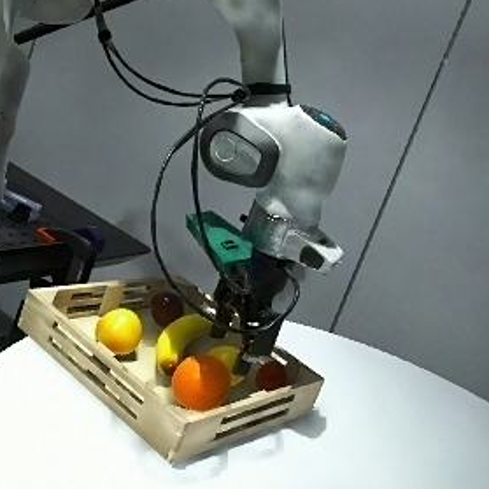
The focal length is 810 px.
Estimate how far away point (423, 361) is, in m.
1.913
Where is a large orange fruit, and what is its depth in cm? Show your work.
Pixel: (202, 372)
Endpoints: (171, 382), (230, 382)
Span in pixels = 230 − 171 = 59 px
True span ≈ 7.2 cm
Depth = focal length × true span ÷ span in pixels = 810 × 7.2 ÷ 59 = 98.8 cm
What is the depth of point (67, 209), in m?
1.458
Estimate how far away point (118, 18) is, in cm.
230.0
